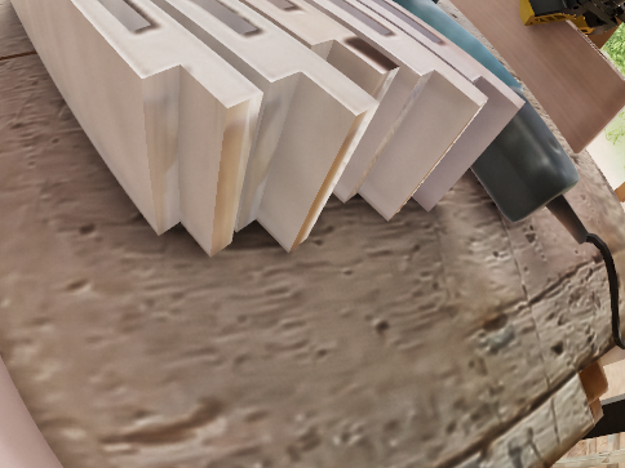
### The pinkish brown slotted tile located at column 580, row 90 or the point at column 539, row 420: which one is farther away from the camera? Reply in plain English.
The pinkish brown slotted tile located at column 580, row 90 sits farther back.

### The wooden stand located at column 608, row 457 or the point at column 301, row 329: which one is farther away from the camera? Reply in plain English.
The wooden stand located at column 608, row 457 sits farther back.

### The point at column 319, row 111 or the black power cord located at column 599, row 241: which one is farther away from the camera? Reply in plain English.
The black power cord located at column 599, row 241 sits farther back.

